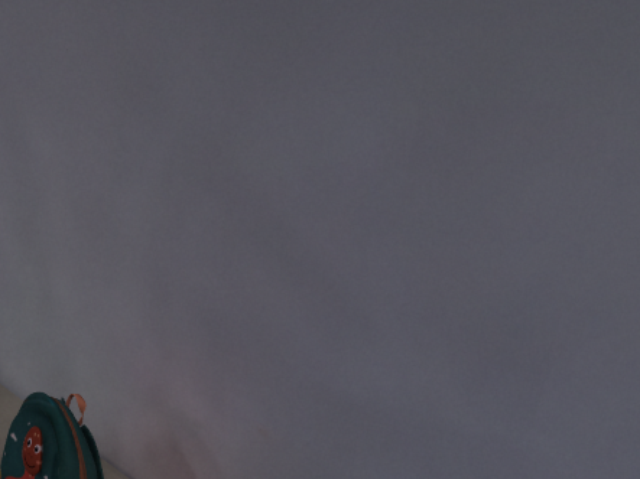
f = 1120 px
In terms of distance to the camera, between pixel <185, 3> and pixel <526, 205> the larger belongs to pixel <185, 3>.
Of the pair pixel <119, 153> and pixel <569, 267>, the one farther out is pixel <119, 153>.
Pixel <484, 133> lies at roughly 4.9 feet from the camera.
